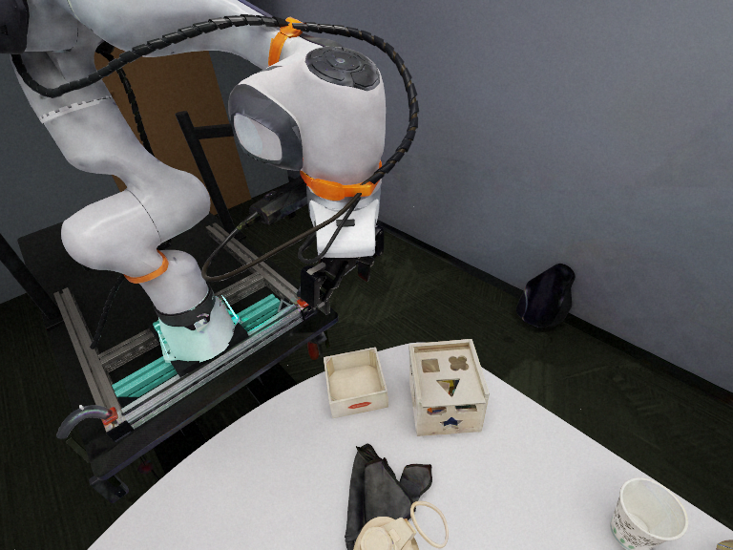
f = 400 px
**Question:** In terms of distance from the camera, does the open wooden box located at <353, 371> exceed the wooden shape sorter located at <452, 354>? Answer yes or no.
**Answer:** Yes.

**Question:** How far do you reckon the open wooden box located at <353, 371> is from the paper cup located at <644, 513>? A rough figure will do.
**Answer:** Somewhere around 62 centimeters.

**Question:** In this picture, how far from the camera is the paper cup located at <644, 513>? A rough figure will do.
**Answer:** It's roughly 68 centimeters from the lens.

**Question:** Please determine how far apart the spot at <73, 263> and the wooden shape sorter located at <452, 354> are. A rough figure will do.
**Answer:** Around 126 centimeters.

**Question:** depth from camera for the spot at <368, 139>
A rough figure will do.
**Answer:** It's roughly 39 centimeters from the lens.

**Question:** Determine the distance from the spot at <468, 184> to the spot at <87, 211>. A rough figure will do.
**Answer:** Somewhere around 180 centimeters.

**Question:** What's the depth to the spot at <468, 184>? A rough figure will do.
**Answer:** It's roughly 209 centimeters from the lens.

